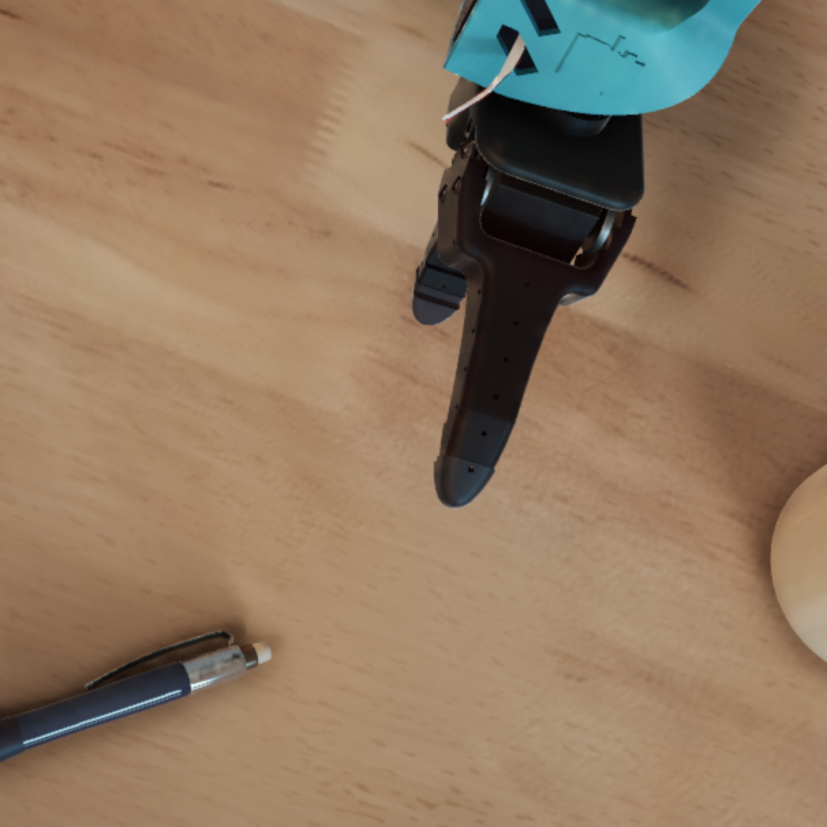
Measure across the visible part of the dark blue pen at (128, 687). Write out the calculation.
True size ≈ 1.5 cm
Edge pixels: (121, 666), (138, 713)
Apparent size = √((138 − 121)² + (713 − 666)²) = 50 px
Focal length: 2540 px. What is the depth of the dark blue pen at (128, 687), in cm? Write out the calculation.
Depth = focal length × true size ÷ apparent size = 2540 × 1.5 ÷ 50 = 76.2 cm
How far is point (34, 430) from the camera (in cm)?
74.4
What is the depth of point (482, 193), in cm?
65.4
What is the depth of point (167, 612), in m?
0.74
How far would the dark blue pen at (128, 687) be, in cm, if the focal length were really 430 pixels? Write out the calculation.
Depth = focal length × true size ÷ apparent size = 430 × 1.5 ÷ 50 = 12.9 cm
